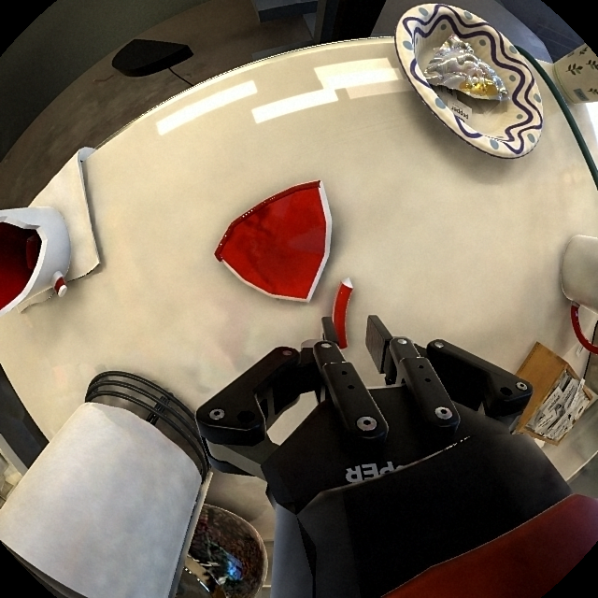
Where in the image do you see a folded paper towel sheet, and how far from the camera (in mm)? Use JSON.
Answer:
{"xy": [66, 192], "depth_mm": 163}

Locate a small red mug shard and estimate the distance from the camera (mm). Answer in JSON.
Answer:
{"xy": [341, 294], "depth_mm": 187}

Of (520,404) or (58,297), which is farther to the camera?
(58,297)

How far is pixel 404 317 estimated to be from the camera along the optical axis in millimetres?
207

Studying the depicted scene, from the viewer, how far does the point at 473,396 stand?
10.4 centimetres

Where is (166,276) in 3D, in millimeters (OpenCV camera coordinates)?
(-107, -18, 196)

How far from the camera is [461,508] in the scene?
0.025 meters

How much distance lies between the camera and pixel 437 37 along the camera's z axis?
125 mm

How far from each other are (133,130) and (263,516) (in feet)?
1.609

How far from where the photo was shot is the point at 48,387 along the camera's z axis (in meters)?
0.236

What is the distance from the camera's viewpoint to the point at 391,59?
0.472 feet

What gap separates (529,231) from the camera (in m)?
0.184

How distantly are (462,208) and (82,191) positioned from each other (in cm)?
32.3

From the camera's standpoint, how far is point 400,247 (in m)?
0.191

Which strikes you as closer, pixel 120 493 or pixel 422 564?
pixel 422 564

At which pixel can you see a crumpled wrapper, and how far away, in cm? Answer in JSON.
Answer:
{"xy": [448, 65], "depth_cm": 12.5}

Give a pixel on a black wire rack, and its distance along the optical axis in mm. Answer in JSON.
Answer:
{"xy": [91, 396], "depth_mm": 200}

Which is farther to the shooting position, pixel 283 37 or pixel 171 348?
pixel 283 37

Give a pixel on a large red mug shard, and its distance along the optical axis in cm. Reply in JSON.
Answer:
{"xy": [268, 243], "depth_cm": 18.4}

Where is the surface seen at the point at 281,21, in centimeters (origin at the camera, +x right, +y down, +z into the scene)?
(-7.8, -125.7, 72.7)

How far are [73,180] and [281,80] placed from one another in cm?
19.7

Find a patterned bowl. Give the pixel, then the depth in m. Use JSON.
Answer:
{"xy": [519, 119], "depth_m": 0.135}

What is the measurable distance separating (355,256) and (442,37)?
0.224 meters
